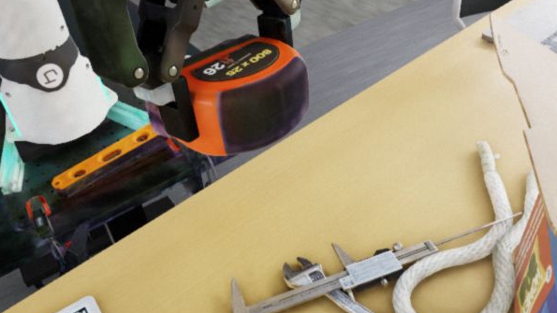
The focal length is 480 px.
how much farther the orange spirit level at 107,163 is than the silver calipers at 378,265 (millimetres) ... 179
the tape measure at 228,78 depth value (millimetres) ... 246
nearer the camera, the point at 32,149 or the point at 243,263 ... point at 243,263
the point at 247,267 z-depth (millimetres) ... 539
